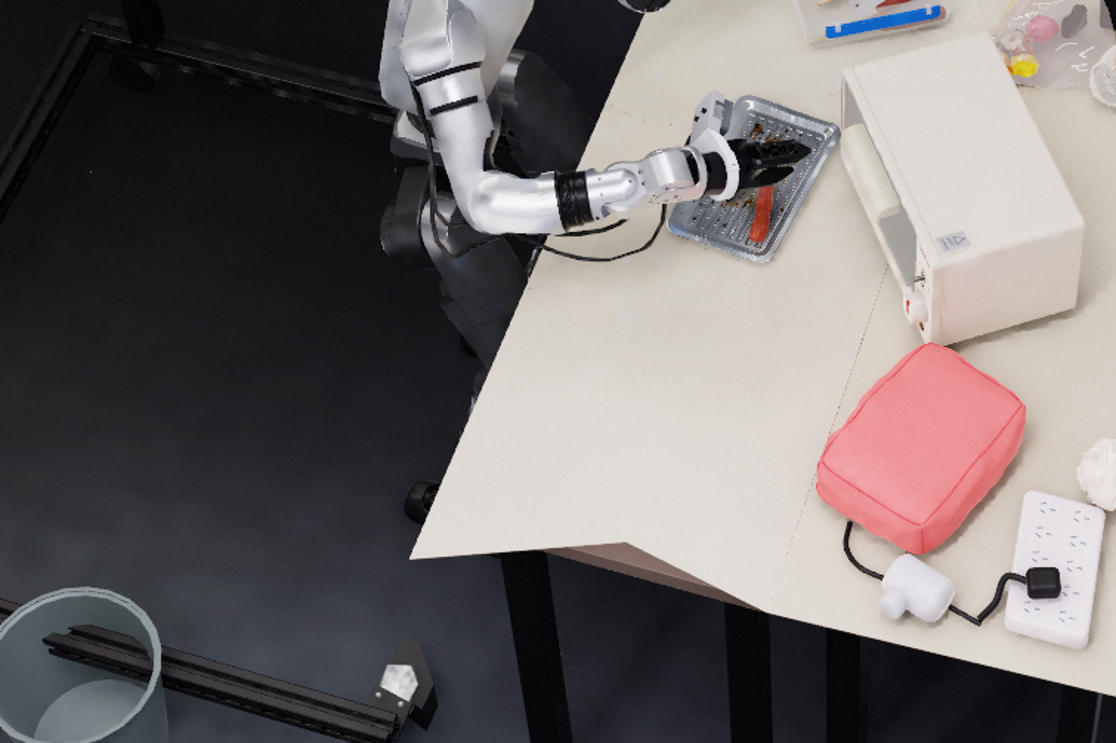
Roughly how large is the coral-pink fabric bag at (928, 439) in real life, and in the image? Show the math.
Actual size ≈ 22.2 cm
Endpoints: (859, 524), (984, 372)
Size in pixels = √((984 - 859)² + (524 - 372)²) = 197 px
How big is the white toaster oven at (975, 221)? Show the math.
Actual size ≈ 33.5 cm
Endpoints: (906, 52), (1018, 324)
Size in pixels = √((1018 - 906)² + (324 - 52)²) = 294 px
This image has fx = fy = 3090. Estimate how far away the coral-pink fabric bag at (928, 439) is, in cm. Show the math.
Distance = focal length · actual size / size in pixels = 3090 · 22.2 / 197 = 348.2 cm
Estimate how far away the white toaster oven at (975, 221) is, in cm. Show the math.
Distance = focal length · actual size / size in pixels = 3090 · 33.5 / 294 = 352.1 cm
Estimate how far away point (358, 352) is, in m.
4.428
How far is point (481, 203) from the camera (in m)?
3.387
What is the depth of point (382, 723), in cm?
392.9
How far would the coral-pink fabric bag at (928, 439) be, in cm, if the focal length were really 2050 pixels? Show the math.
Distance = focal length · actual size / size in pixels = 2050 · 22.2 / 197 = 231.0 cm
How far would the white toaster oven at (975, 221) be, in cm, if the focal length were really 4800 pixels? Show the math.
Distance = focal length · actual size / size in pixels = 4800 · 33.5 / 294 = 546.9 cm
